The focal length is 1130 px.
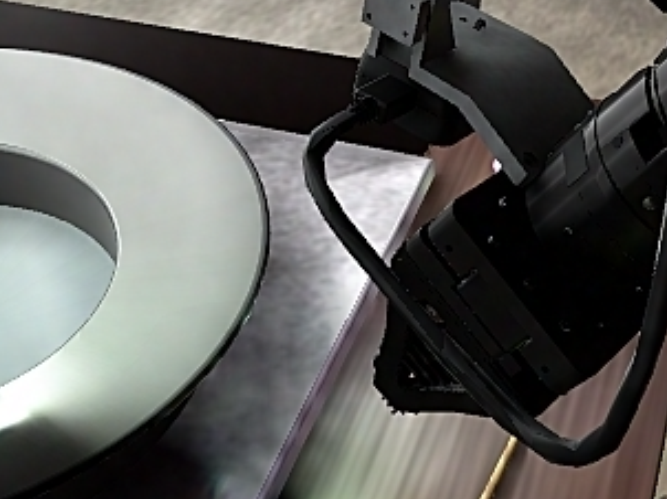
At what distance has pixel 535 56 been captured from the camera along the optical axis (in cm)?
37.2

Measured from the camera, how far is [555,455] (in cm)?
24.2

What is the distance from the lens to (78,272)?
710 mm

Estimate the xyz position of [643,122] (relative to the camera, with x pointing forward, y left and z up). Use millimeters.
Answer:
(309, -85, 34)

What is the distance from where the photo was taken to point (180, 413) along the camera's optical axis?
61.3 cm

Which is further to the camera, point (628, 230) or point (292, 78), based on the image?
point (292, 78)

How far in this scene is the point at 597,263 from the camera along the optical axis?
1.080ft

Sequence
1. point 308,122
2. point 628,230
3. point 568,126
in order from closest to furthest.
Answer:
1. point 628,230
2. point 568,126
3. point 308,122

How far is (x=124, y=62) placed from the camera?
89.7 cm

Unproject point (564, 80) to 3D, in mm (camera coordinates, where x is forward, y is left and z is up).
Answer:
(372, -76, 55)

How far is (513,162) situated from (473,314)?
47 mm

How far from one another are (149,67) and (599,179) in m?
0.624

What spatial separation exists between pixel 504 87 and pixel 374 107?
0.134 feet

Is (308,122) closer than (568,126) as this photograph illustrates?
No

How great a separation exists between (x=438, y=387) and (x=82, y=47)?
62.0cm

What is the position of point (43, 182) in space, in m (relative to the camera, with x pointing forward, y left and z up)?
(0.736, 0.187, 0.043)

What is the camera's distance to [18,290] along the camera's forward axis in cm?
69.9

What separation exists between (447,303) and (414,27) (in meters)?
0.083

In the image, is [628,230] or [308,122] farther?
[308,122]

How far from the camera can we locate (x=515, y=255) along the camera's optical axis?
1.085 ft

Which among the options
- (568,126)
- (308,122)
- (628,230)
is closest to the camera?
(628,230)

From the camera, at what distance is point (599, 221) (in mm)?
322
